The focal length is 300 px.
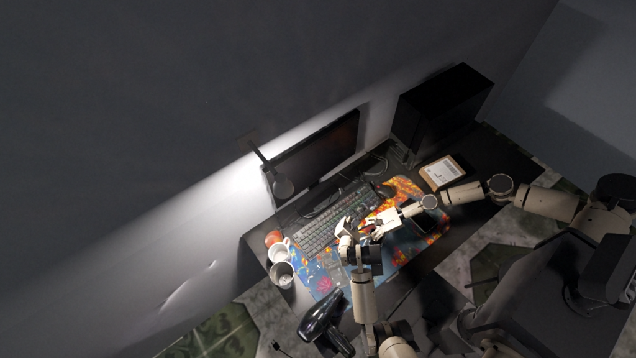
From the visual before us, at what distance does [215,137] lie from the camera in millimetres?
887

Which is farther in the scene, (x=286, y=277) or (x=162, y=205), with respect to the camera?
(x=286, y=277)

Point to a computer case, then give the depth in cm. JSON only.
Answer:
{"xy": [420, 133], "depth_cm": 129.4}

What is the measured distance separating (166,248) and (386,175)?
101.6cm

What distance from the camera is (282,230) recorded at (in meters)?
1.371

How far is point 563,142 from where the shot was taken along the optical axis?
2.190m

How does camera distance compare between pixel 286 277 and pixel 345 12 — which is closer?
pixel 345 12

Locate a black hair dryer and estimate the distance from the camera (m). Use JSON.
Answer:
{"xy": [310, 321], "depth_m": 1.087}

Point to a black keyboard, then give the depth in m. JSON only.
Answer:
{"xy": [361, 209], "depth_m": 1.373}

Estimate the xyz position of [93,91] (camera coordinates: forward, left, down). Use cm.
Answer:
(60.5, 44.9, -17.6)

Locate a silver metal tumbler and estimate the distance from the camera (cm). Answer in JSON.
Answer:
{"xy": [276, 270], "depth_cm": 119.5}

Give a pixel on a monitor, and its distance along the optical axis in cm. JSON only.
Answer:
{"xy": [316, 162], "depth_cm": 126.0}

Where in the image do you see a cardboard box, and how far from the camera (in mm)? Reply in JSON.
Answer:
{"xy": [439, 177], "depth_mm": 1437}

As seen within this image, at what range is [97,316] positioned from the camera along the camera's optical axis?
3.779ft

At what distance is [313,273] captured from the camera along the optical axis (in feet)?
4.139

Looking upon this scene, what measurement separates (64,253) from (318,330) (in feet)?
2.693

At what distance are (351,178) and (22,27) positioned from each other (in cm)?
122.6

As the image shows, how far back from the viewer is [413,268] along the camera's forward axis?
1.261 metres

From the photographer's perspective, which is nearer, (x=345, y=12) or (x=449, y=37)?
(x=345, y=12)

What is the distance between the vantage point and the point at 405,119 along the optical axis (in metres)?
1.334

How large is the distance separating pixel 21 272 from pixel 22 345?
0.416 meters

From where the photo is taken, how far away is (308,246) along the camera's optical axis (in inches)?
50.83

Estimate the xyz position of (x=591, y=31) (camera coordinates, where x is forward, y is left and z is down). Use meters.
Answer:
(1.731, -1.564, -0.843)
